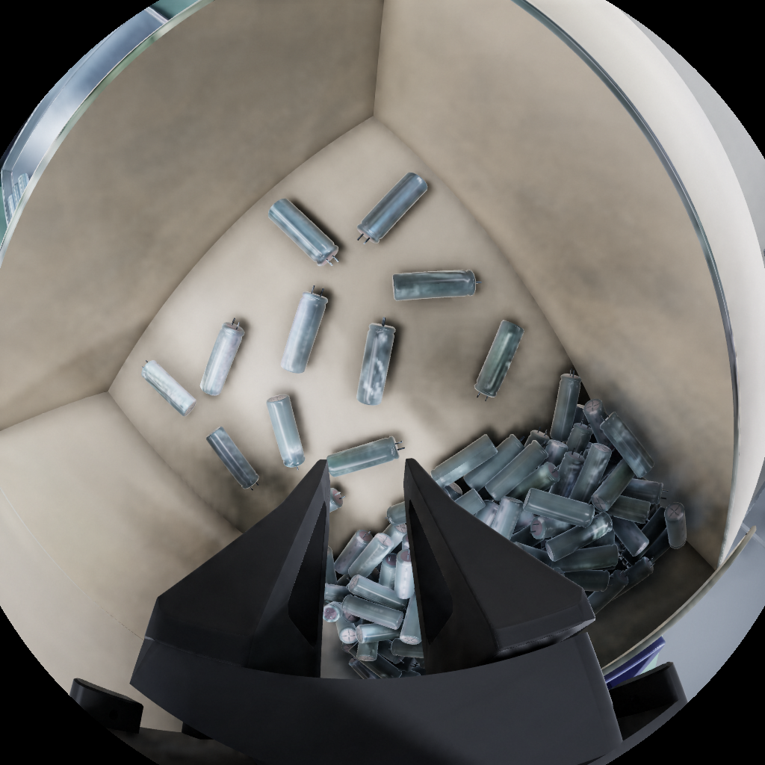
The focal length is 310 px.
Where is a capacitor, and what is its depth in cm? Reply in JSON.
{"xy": [379, 341], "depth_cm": 14.6}
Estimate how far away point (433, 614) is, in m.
0.072
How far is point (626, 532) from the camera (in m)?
0.124
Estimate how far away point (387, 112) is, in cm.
11.2
